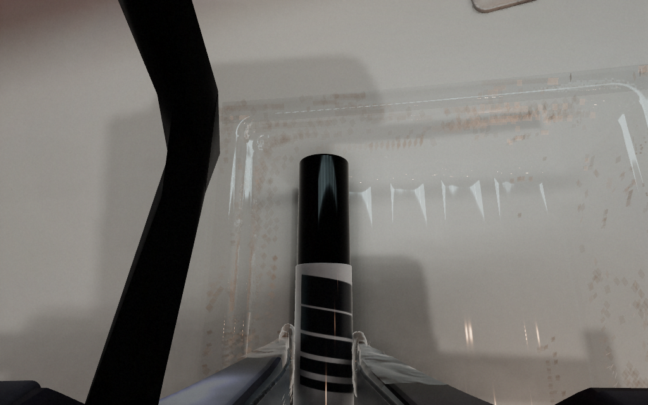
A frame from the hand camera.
Depth reading at point (320, 226)?

~9.8 cm

Depth reading at point (330, 219)?

~9.9 cm

Depth reading at point (155, 207)?

~2.1 cm

Depth reading at point (129, 315)?

~1.9 cm

Depth reading at point (260, 371)?

~6.4 cm

